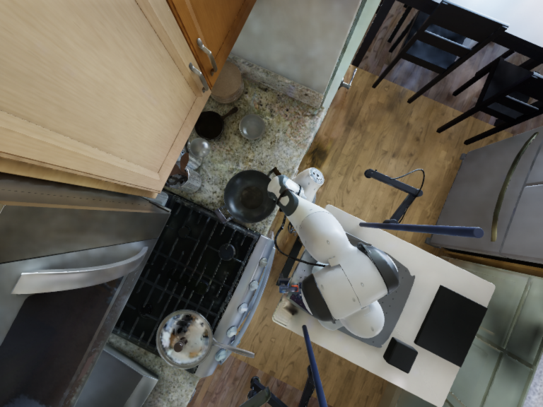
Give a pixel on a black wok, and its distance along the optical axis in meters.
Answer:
(239,194), 1.146 meters

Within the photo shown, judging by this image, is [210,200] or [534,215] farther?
[534,215]

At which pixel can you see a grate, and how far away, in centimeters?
(148, 345), 108.1 centimeters

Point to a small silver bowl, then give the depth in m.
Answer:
(250, 128), 1.175 m

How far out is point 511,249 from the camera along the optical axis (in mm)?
1291

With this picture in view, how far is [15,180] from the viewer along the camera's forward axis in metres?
0.316

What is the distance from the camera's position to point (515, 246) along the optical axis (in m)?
1.279

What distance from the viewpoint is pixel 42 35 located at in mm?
261

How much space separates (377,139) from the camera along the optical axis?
6.898 ft

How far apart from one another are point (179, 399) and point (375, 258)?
1.255 m

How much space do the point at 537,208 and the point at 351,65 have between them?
71.99 inches

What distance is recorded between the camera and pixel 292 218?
0.618m

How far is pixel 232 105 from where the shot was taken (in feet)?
3.893

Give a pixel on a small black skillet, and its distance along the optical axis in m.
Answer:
(211, 124), 1.175 m

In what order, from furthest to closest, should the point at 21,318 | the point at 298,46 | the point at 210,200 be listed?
1. the point at 210,200
2. the point at 298,46
3. the point at 21,318

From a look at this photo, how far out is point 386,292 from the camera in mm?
457

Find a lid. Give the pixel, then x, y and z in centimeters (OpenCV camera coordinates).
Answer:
(189, 349), at (-37.3, 66.1, 98.4)

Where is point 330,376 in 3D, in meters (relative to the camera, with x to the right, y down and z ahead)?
(0.530, 1.558, 1.949)

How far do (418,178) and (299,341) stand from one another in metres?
1.886

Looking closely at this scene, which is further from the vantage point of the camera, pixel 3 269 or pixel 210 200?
pixel 210 200

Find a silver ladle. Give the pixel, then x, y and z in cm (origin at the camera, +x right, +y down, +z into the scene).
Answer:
(200, 149), at (-30.3, -23.0, 92.5)

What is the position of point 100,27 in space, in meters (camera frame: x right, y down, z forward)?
(-0.248, -0.254, 0.314)

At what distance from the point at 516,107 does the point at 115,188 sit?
7.953 feet
